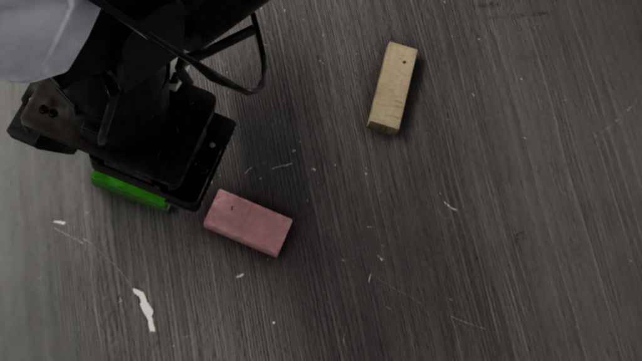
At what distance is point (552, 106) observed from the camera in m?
0.731

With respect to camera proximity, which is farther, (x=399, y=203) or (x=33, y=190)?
(x=399, y=203)

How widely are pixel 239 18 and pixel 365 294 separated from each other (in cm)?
26.5

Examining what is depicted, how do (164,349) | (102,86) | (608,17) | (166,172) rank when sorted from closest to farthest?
(102,86) < (166,172) < (164,349) < (608,17)

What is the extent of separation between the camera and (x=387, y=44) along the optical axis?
2.381ft

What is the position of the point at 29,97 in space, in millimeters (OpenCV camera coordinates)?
(-182, -52, 540)

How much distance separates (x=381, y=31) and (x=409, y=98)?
0.064m

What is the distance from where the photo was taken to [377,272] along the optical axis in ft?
2.164

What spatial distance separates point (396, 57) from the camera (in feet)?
2.318

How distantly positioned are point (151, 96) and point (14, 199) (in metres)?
0.230

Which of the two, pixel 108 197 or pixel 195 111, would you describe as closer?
pixel 195 111

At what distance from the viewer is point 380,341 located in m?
0.643

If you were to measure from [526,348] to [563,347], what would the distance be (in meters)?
0.029

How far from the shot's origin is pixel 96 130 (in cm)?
48.3

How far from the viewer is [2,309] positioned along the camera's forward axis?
609 mm

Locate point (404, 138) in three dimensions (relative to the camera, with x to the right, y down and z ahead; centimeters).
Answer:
(6.7, -3.4, 70.0)

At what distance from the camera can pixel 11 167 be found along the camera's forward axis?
0.643 m
